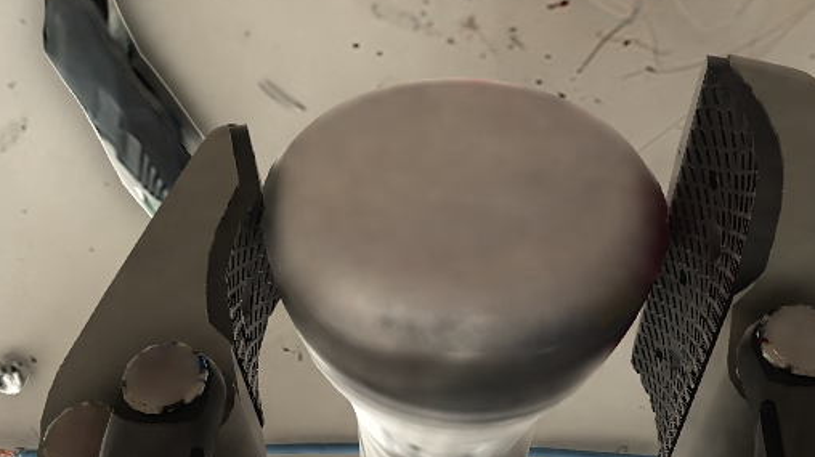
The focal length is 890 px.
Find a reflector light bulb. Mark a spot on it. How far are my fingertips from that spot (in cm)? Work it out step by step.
Where the fingertips would meet: at (465, 131), depth ≈ 13.1 cm
Reflector light bulb: at (499, 206), depth ≈ 10.9 cm
Forward = object depth - fingertip depth = 10.9 - 13.1 = -2.2 cm
Right of the fingertips ≈ 0.4 cm
Down from the fingertips ≈ 1.2 cm
Distance = √(forward² + right² + down²) = √((-2.2)² + 0.4² + 1.2²) = 2.5 cm
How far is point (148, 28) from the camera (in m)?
0.238
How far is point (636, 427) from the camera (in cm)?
30.8
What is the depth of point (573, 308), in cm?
10.1
